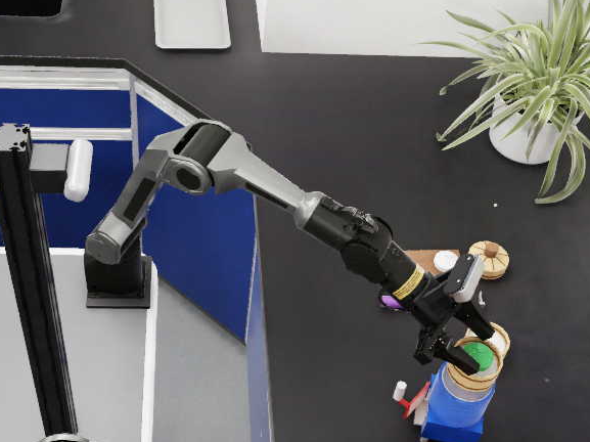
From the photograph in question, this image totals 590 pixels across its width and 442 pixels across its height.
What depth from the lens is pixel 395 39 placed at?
80.94 inches

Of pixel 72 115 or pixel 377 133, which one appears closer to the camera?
pixel 377 133

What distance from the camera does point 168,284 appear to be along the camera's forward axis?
2.575 meters

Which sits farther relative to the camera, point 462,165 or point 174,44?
point 174,44

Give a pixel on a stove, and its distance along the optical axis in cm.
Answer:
(452, 411), 134.4 cm

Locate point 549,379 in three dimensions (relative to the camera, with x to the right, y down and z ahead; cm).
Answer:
(42.4, 26.3, 152.6)

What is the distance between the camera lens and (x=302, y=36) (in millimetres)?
2027

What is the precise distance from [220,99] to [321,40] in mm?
281

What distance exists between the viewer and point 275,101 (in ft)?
6.360

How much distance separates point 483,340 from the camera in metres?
1.315

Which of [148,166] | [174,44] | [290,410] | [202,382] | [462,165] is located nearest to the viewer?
[148,166]

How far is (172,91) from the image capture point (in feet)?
6.324

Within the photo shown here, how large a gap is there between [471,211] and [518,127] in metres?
0.252

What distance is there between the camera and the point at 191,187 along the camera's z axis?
1.250 m

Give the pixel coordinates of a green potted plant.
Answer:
(548, 117)

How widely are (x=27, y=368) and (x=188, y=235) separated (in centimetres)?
86.5

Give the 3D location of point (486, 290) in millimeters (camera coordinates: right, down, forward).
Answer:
(341, 123, 1645)

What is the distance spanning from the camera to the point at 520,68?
1.786 meters

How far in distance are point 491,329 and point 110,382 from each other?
59.3 cm

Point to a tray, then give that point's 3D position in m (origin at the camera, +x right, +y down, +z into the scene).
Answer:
(178, 13), at (-0.264, -0.467, 2.109)
